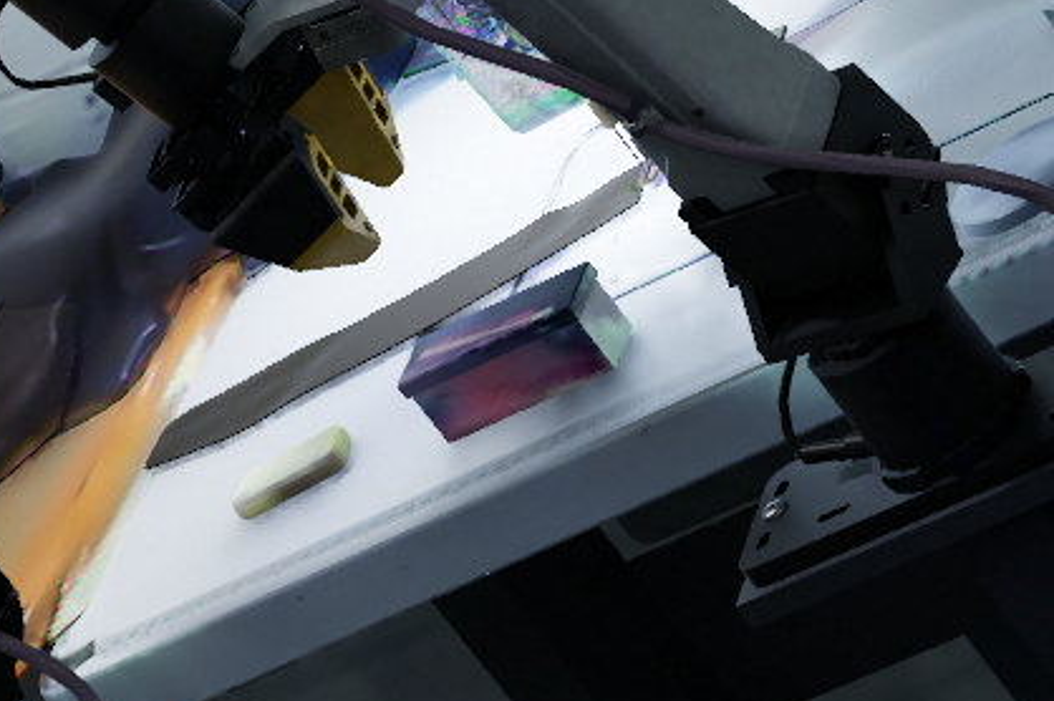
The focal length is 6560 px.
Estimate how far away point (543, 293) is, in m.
2.858
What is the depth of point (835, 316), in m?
2.512
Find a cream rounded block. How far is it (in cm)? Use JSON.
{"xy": [283, 467], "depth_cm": 296.0}
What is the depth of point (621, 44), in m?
2.436
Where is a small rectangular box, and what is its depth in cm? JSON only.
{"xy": [465, 414], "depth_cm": 288.2}
